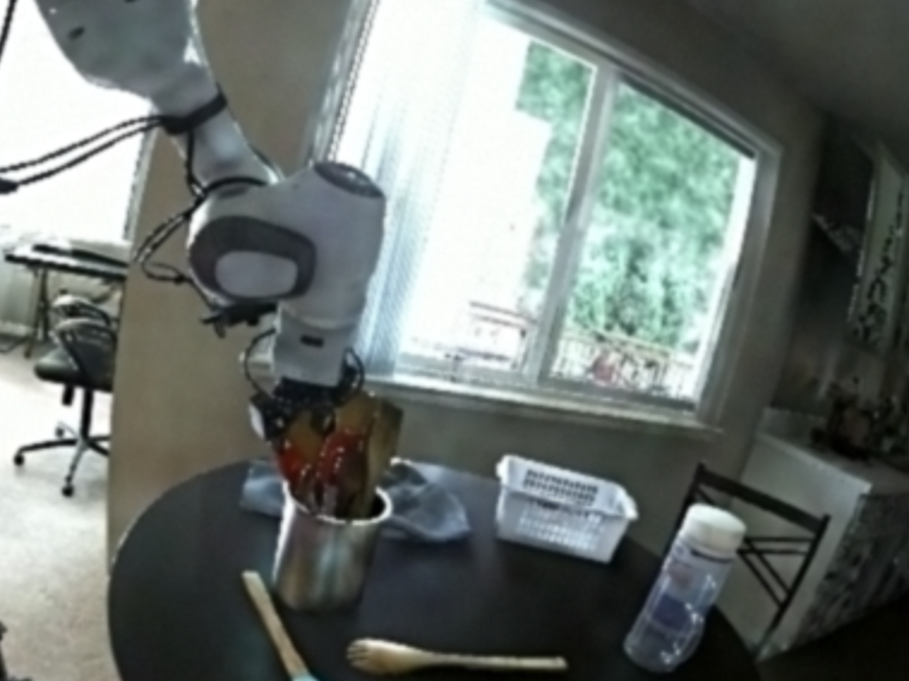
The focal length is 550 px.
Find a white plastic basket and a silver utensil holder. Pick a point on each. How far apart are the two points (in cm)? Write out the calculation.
White plastic basket: pixel (612, 528), depth ≈ 98.0 cm
Silver utensil holder: pixel (320, 571), depth ≈ 64.9 cm
Difference across the image ≈ 51.0 cm
Depth difference = 98.0 - 64.9 = 33.1 cm
Straight-line distance = sqrt(difference across the image^2 + depth difference^2) = sqrt(51.0^2 + 33.1^2) = 60.8 cm
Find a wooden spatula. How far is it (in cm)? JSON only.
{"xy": [377, 447], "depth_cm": 74.4}
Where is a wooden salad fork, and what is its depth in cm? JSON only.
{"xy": [408, 658], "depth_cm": 61.1}
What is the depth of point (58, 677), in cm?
107.4
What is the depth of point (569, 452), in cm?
181.8
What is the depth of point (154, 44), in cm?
30.8
